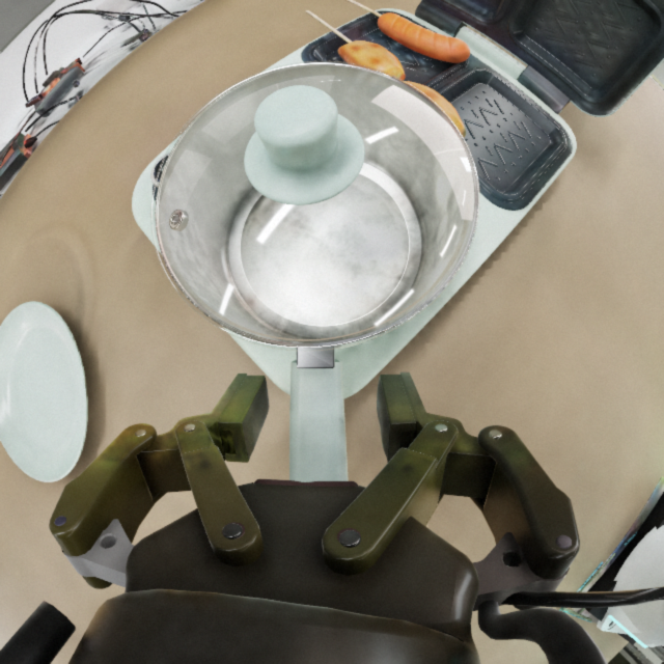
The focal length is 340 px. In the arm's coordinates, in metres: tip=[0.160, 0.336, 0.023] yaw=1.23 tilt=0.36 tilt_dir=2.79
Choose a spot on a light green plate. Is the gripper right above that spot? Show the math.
Light green plate: pixel (35, 446)
Spot straight below the gripper: (328, 380)
Offset right in the picture ≈ -0.345 m
Offset up in the picture ≈ -0.092 m
Picture right, in the arm's axes = (cos(yaw), sin(yaw)) = (cos(1.23), sin(1.23)) = (0.334, 0.942)
Picture up, in the arm's axes = (-sin(yaw), cos(yaw)) = (-0.942, 0.334)
Move = offset right × picture right + offset up × picture up = -0.345 × (0.334, 0.942) + (-0.092) × (-0.942, 0.334) = (-0.029, -0.356) m
New position = tip + move = (0.160, 0.336) + (-0.029, -0.356) = (0.131, -0.020) m
Distance to move = √((-0.029)² + (-0.356)²) = 0.357 m
Lined up (within 0.02 m)? 0.357 ≥ 0.02, so no
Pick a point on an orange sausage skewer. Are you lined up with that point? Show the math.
Orange sausage skewer: pixel (423, 46)
Spot straight below the gripper: (328, 380)
Offset right in the picture ≈ 0.092 m
Offset up in the picture ≈ 0.295 m
Picture right, in the arm's axes = (cos(yaw), sin(yaw)) = (cos(1.23), sin(1.23)) = (0.334, 0.942)
Picture up, in the arm's axes = (-sin(yaw), cos(yaw)) = (-0.942, 0.334)
Move = offset right × picture right + offset up × picture up = 0.092 × (0.334, 0.942) + 0.295 × (-0.942, 0.334) = (-0.247, 0.185) m
New position = tip + move = (0.160, 0.336) + (-0.247, 0.185) = (-0.087, 0.521) m
Distance to move = √((-0.247)² + 0.185²) = 0.309 m
Lined up (within 0.02 m)? 0.309 ≥ 0.02, so no
